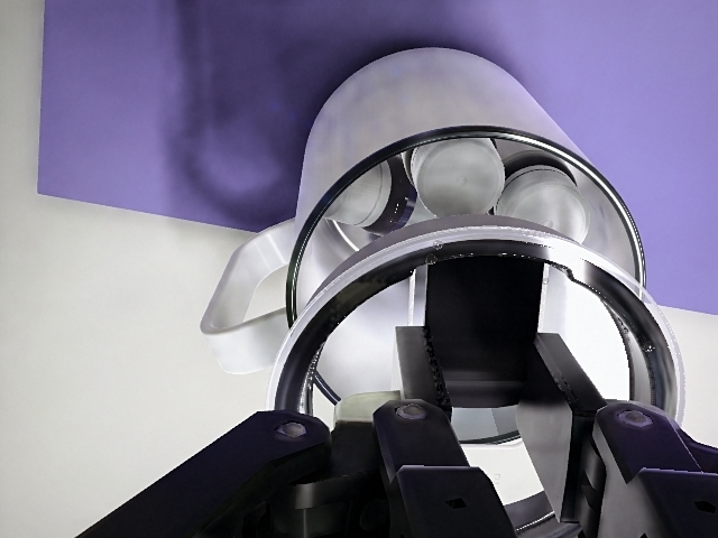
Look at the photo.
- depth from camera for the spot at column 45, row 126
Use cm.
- approximately 27.2 cm
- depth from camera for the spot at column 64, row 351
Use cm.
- approximately 31.3 cm
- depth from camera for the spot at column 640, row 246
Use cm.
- approximately 18.6 cm
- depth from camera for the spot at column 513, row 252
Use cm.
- approximately 15.1 cm
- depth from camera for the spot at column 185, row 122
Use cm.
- approximately 27.3 cm
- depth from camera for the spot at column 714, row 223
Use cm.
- approximately 29.2 cm
